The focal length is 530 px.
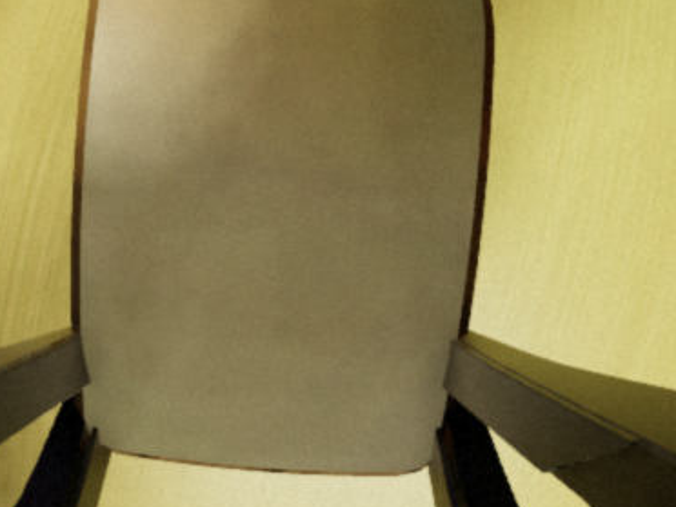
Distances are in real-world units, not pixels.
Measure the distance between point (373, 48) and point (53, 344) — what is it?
0.065 meters

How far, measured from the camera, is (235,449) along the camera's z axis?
84mm

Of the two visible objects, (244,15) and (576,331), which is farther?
(576,331)

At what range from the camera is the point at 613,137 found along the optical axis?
22.1 centimetres

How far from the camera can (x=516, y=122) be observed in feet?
0.726

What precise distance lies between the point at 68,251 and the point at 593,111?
256 millimetres

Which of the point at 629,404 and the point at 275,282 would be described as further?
the point at 275,282

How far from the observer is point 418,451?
0.088 m

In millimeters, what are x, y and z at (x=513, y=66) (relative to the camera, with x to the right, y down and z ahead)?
(80, -81, 219)

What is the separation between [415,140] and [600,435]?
50 millimetres

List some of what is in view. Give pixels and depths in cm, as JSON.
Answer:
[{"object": "bread slice", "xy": [344, 218], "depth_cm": 7.9}]

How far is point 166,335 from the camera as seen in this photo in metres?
0.080

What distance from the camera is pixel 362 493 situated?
0.240 meters

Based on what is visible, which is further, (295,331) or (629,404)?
(295,331)

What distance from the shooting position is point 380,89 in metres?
0.076

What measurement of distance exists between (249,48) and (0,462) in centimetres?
29.1

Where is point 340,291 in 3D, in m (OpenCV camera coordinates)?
(0.000, 0.006, 0.081)

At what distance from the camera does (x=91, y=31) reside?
0.071 metres
